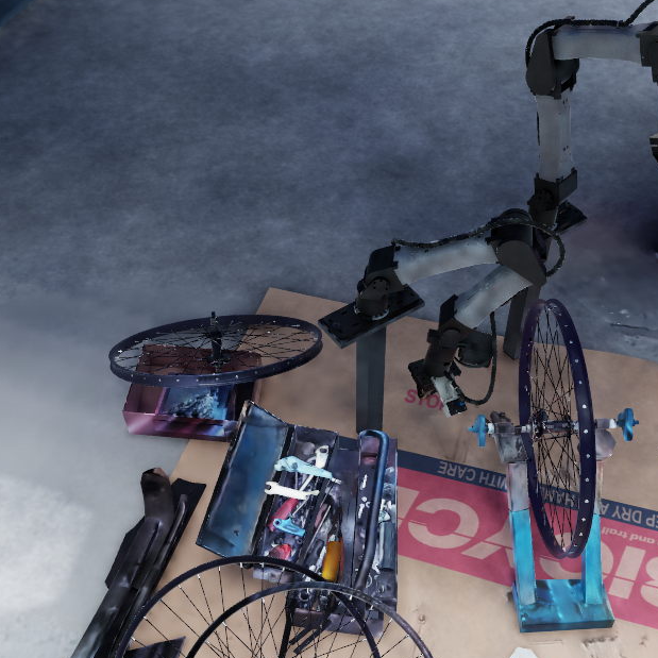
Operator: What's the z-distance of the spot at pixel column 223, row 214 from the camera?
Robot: 2.75 meters
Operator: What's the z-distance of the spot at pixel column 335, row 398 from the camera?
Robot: 2.24 meters
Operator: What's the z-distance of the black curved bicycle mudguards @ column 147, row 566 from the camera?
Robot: 1.90 meters
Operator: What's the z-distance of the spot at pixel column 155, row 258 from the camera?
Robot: 2.61 meters
